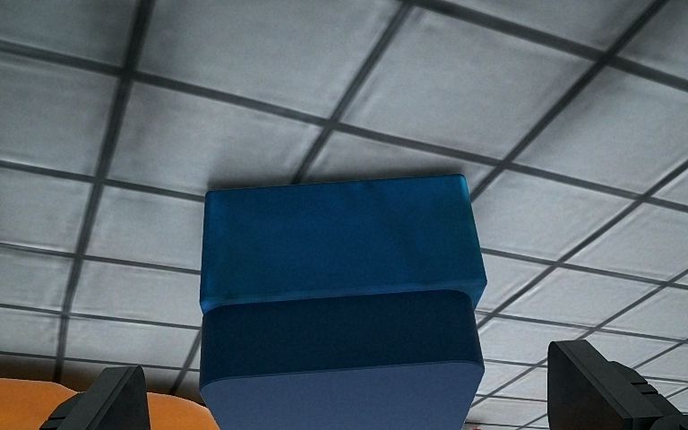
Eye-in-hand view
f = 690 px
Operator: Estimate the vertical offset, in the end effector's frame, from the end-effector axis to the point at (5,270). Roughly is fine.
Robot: 1 cm up
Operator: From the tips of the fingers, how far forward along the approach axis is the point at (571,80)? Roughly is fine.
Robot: 1 cm
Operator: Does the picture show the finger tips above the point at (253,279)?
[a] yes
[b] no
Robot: b
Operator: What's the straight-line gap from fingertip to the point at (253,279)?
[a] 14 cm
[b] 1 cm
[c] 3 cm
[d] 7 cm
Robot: c
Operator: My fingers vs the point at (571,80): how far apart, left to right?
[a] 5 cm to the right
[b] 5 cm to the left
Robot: a
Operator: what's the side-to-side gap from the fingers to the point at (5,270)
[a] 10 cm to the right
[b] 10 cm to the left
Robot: b
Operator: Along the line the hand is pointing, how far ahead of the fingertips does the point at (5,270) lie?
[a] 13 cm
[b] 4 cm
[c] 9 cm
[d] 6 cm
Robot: d
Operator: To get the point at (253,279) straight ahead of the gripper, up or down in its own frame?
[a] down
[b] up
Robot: b
